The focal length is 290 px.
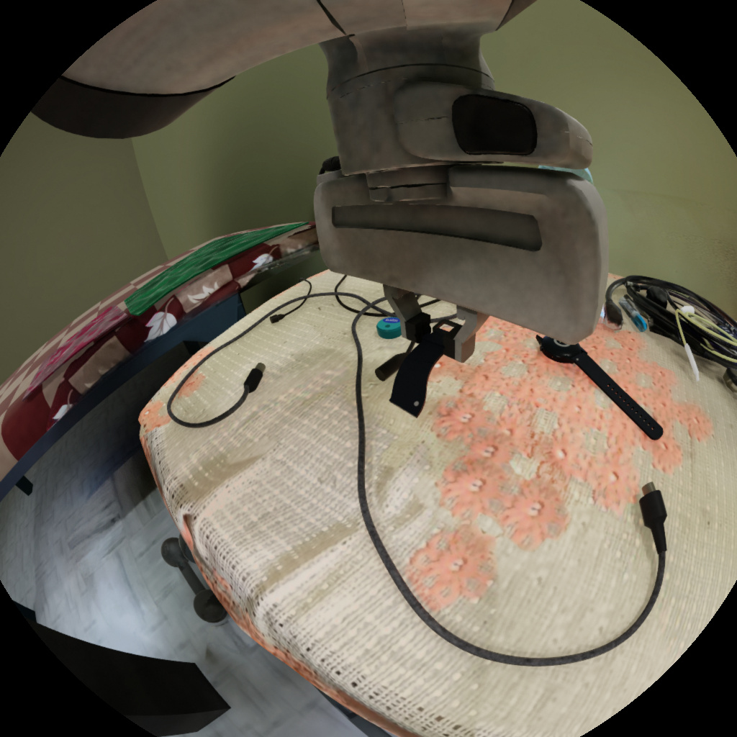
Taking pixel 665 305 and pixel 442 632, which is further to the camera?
pixel 665 305

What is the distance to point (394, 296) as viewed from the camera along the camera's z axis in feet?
0.643

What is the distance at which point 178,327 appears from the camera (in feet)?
1.959

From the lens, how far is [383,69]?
73 mm

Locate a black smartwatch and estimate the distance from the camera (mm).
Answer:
(594, 372), 220 mm

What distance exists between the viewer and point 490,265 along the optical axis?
12.0cm

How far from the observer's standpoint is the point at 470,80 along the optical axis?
0.242 feet

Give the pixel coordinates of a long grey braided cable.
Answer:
[648, 508]

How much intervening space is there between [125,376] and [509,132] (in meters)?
0.763

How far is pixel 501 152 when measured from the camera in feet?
0.242

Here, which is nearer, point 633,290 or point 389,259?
point 389,259

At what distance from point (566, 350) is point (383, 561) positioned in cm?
24.8

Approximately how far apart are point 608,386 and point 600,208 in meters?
0.197

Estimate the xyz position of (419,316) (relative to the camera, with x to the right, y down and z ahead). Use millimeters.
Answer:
(37, -38, 207)

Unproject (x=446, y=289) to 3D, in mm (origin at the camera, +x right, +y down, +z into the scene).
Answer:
(41, -42, 148)

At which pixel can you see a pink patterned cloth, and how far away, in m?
(81, 342), 0.451 m

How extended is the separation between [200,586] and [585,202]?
0.827 m

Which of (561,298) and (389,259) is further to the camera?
(389,259)

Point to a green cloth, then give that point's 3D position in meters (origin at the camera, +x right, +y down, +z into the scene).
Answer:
[136, 300], at (-0.617, -0.181, 0.593)

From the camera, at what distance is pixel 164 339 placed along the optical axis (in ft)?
1.885

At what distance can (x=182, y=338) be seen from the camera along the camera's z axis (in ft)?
2.003
